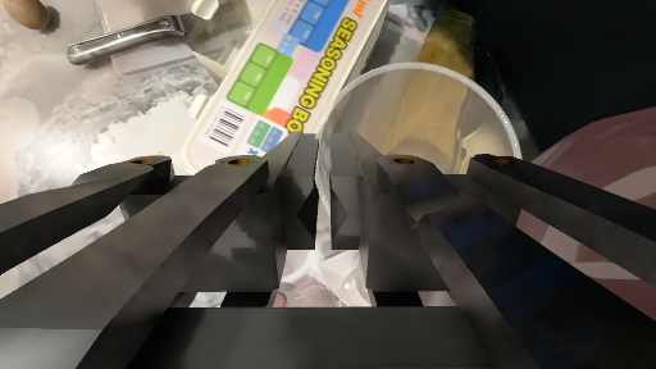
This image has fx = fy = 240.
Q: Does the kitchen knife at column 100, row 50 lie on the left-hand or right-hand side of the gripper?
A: left
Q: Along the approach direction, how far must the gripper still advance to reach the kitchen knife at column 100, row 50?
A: 18.1 cm
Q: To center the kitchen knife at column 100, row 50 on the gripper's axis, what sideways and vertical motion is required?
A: 23.8 cm to the left; 6.5 cm up
